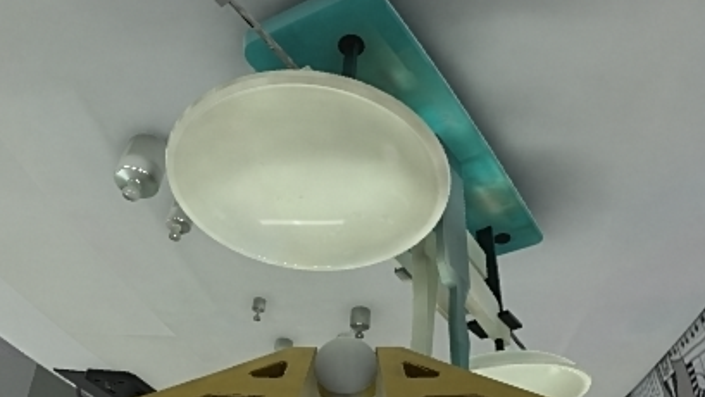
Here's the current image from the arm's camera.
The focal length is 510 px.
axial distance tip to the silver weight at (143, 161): 0.132 m
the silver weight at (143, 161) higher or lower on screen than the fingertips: Higher
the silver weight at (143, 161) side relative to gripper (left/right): Left
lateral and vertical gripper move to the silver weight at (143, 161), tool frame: Left: 0.094 m, down: 0.013 m
